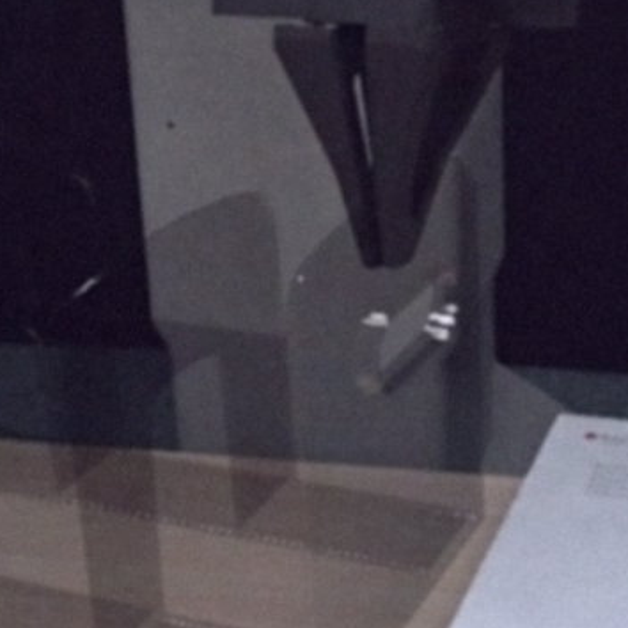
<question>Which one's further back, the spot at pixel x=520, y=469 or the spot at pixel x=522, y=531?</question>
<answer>the spot at pixel x=520, y=469</answer>
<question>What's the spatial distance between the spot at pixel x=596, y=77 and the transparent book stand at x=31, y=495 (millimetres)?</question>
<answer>1881 millimetres</answer>
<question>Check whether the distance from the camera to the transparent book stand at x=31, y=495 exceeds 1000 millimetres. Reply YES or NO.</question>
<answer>NO</answer>
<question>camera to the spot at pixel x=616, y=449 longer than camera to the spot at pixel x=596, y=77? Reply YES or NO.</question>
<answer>NO</answer>
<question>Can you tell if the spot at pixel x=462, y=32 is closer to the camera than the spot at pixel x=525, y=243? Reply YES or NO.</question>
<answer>YES</answer>
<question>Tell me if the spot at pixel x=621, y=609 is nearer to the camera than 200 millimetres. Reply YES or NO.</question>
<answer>NO</answer>
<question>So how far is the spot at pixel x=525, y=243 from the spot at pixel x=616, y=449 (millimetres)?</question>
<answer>1737 millimetres</answer>
